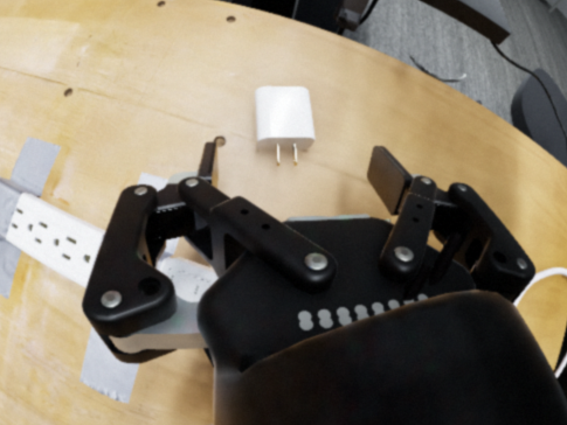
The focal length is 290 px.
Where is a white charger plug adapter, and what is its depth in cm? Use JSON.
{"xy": [274, 119], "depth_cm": 20.1}
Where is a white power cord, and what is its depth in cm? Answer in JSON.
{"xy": [537, 276], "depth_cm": 19.1}
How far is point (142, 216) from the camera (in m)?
0.089
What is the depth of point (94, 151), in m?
0.221
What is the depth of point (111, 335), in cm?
5.9
